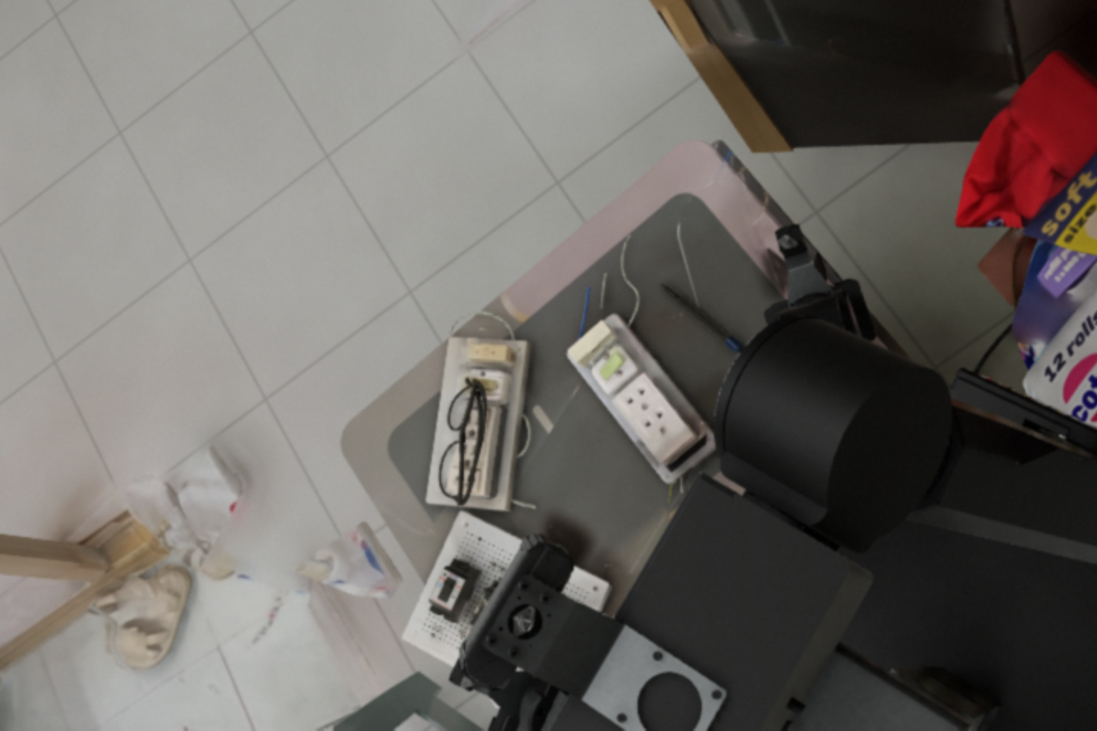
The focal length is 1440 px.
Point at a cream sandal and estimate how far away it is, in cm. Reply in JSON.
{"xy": [156, 629], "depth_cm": 232.4}
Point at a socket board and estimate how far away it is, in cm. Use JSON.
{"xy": [507, 391], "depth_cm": 167.4}
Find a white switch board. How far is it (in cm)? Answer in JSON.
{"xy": [633, 373], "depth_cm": 162.8}
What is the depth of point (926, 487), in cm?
94.9
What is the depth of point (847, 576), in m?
0.86
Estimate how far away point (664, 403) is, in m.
1.60
